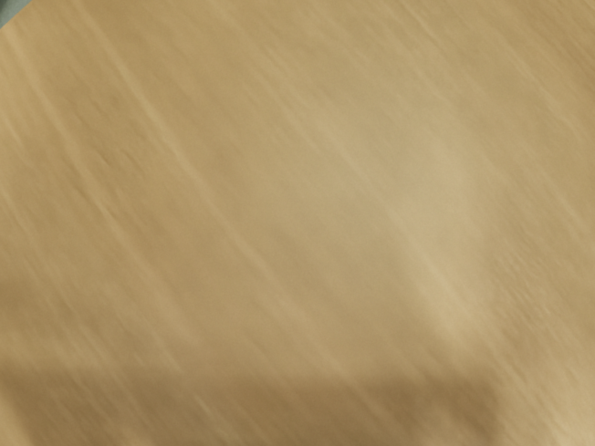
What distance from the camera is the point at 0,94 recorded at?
0.522 ft

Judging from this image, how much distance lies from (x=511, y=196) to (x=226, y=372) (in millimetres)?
88

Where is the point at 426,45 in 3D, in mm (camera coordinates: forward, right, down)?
(150, 36, -50)

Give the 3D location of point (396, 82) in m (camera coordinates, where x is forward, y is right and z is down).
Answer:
(0.149, 0.027, -0.038)

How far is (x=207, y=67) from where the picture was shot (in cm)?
15.4

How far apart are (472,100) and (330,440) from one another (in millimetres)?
99

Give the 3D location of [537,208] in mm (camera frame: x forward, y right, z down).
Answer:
(142, 64, -4)

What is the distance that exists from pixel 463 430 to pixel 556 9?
4.91 inches

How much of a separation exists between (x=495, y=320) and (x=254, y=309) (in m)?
0.063

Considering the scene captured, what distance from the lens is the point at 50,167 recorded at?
154 millimetres

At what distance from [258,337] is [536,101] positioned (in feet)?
0.326

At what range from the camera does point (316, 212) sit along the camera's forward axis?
0.480 ft

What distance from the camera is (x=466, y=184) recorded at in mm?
144

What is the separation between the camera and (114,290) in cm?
14.8

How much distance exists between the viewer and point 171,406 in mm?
143

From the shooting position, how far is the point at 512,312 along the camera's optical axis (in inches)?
5.47

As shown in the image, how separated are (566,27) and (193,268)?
12.8cm

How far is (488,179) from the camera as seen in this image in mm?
144
